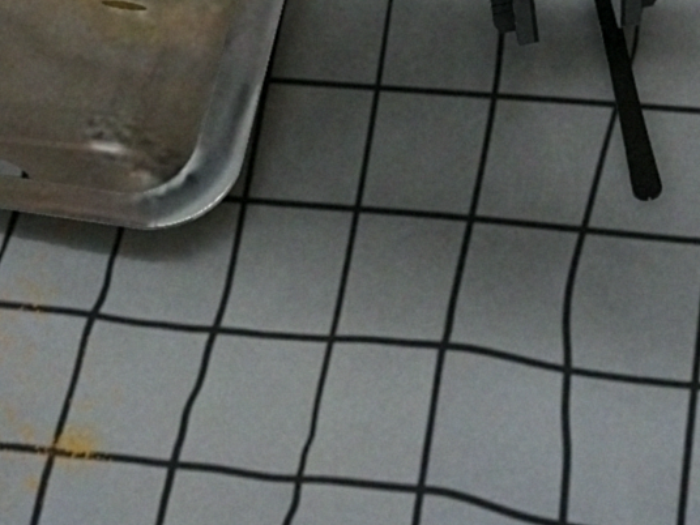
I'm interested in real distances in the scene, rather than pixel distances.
how far away is the point at x=324, y=365 from the point at x=558, y=366
Answer: 7.1 centimeters
What depth would a depth sensor at the camera report for the point at x=651, y=21?
Answer: 59.7 centimeters
What is the distance between the camera and the point at x=324, y=365?
Answer: 54.8 centimeters
Please give distance of the point at x=240, y=205 from the point at x=298, y=199.
Answer: 1.9 centimeters
Report the depth value at the point at x=558, y=366.
Answer: 53.8 centimeters
